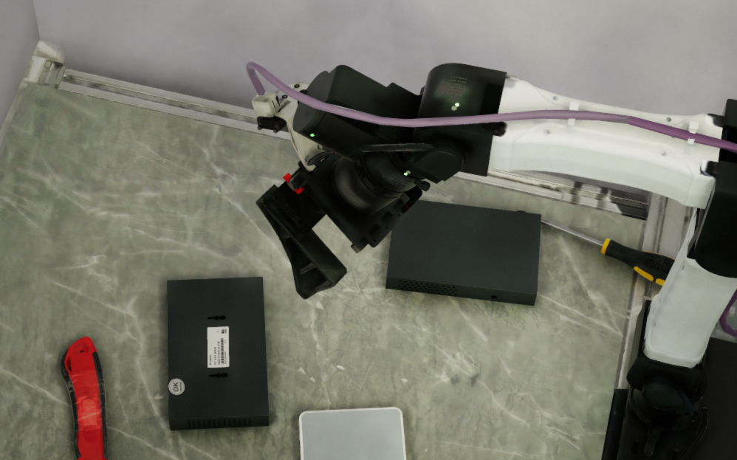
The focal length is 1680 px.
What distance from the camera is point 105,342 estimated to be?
5.684 ft

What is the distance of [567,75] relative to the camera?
177.0 centimetres

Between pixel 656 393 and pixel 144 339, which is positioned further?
pixel 144 339

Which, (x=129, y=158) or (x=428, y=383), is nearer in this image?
(x=428, y=383)

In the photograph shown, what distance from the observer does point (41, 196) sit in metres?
1.818

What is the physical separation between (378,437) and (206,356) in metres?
0.193

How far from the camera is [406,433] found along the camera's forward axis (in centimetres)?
170.0

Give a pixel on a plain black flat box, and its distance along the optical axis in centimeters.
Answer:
(430, 265), 177.1 centimeters

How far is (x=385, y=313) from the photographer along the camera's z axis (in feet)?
5.804

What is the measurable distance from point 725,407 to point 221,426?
513mm

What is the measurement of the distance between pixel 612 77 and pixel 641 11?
0.111 metres

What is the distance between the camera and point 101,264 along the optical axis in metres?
1.779

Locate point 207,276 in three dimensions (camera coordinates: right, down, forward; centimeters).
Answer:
(-17.0, 4.9, 177.9)

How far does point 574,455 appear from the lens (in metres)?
1.699

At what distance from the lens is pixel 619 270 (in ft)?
5.947

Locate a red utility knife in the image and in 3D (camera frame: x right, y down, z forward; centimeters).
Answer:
(86, 411), at (-28.1, 18.1, 167.2)

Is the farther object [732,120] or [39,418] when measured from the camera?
[39,418]

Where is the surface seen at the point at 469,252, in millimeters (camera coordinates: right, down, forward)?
(107, 24, 1782)

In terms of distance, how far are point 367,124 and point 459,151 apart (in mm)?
85
